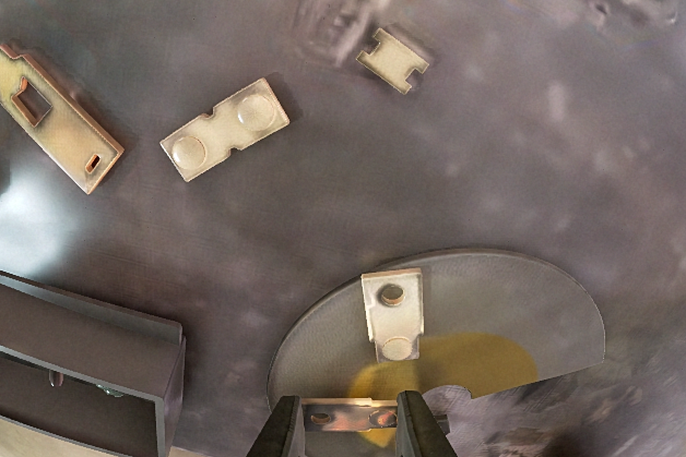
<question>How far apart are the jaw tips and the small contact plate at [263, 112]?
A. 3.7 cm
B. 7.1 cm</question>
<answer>B</answer>
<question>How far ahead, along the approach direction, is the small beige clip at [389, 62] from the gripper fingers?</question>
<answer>0.8 cm</answer>
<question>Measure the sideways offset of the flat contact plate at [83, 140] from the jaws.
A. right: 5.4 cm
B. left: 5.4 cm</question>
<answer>B</answer>
